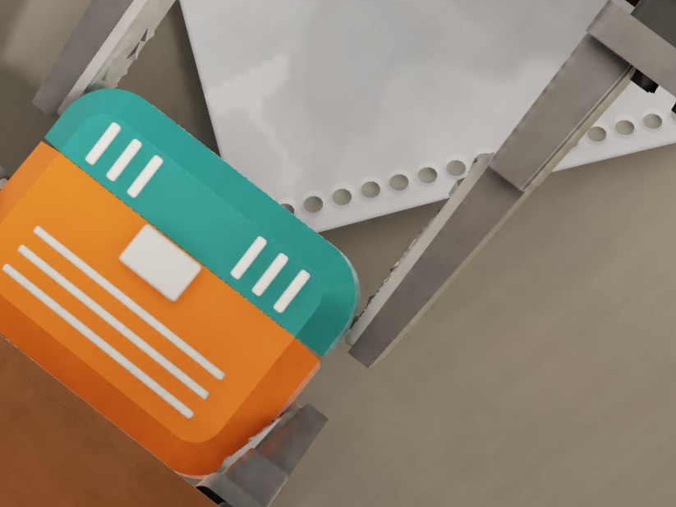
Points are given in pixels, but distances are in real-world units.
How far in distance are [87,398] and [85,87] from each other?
0.177 feet

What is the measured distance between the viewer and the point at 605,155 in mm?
392

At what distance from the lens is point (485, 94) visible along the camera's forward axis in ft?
1.32

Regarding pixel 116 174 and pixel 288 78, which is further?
pixel 288 78

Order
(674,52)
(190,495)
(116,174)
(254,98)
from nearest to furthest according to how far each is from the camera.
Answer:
(190,495)
(674,52)
(116,174)
(254,98)

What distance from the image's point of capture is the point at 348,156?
0.40 metres

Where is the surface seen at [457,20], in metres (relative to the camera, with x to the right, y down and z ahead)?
(0.025, -0.049, 0.409)

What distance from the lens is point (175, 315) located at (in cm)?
31.5

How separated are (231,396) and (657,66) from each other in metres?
0.09

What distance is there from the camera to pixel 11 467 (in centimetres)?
22.2

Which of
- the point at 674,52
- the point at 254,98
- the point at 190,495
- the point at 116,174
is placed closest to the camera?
the point at 190,495

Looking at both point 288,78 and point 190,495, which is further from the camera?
point 288,78

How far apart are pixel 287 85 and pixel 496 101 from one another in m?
0.04

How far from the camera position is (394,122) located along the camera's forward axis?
398mm

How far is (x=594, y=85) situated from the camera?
30.6 cm

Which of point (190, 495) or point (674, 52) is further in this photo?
point (674, 52)

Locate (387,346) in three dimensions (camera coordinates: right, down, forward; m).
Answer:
(0.008, 0.015, 0.322)

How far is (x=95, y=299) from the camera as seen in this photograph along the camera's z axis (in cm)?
31.5

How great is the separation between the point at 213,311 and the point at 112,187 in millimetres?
27

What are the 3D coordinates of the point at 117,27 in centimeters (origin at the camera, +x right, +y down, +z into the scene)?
(-3.7, -3.8, 32.8)

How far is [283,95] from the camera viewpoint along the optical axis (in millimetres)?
401

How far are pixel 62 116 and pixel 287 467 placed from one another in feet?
0.24
